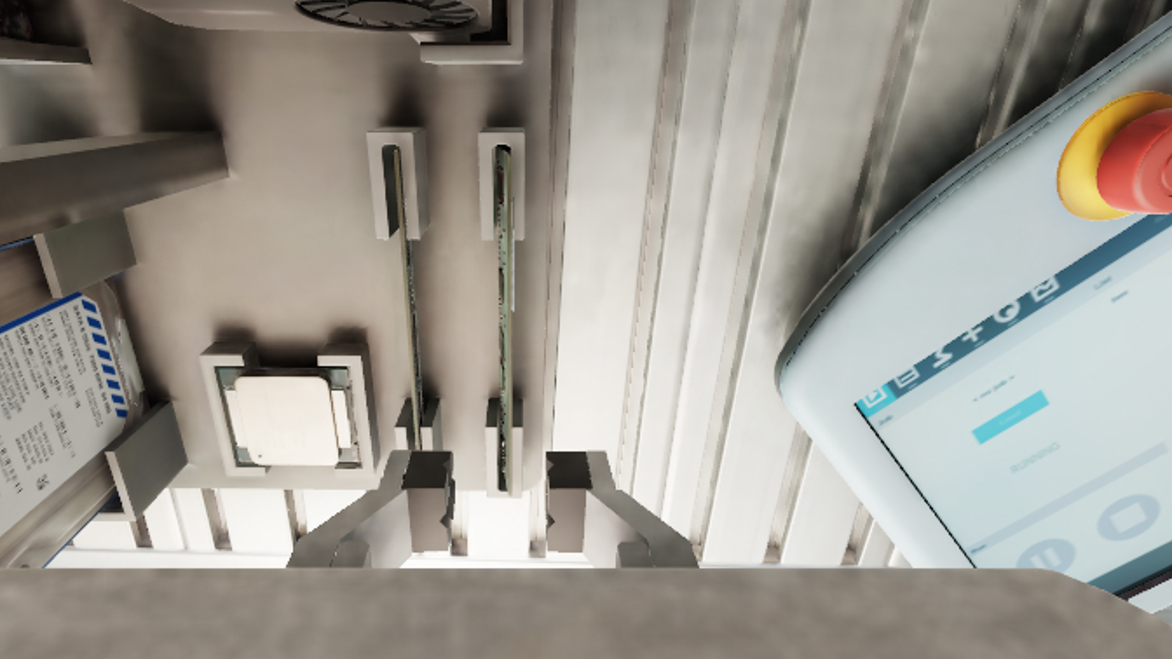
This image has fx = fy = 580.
estimated depth of the silver cpu at (281, 436) (mm) ... 244
camera-to-green ram at (508, 251) distance (mm) ... 196
the silver cpu at (281, 436) real width (mm) ... 52
